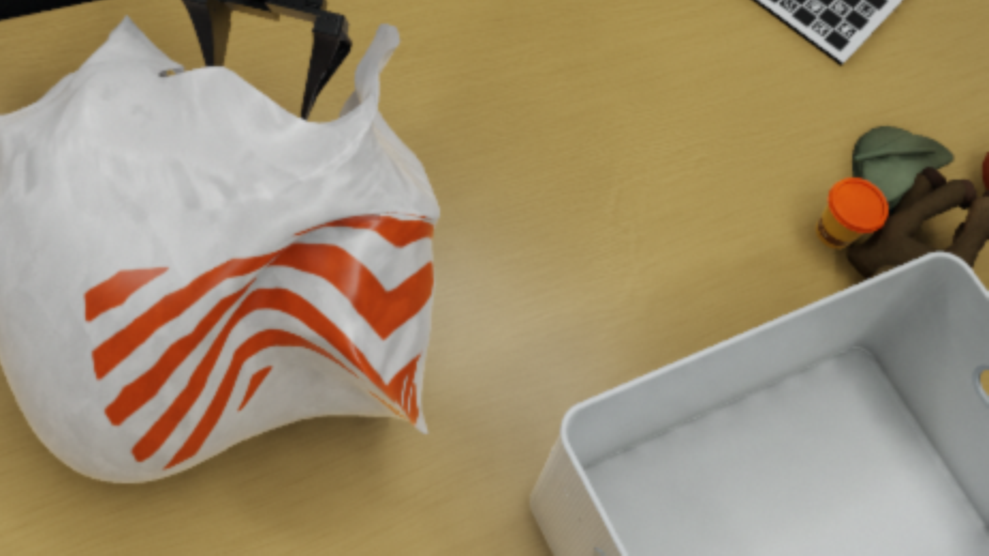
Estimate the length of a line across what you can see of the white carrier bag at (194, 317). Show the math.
Physical size ≈ 29.4 cm
Endpoints: (190, 468), (203, 68)
Size in pixels = √((203 − 190)² + (468 − 68)²) = 400 px
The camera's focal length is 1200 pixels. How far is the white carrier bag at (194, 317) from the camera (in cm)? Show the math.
Depth = focal length × physical size / size in pixels = 1200 × 29.4 / 400 = 88.2 cm
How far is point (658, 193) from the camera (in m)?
1.151
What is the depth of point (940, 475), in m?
1.044
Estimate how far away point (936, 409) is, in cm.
103.7
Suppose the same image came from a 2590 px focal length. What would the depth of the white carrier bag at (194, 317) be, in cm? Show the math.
Depth = focal length × physical size / size in pixels = 2590 × 29.4 / 400 = 190.4 cm
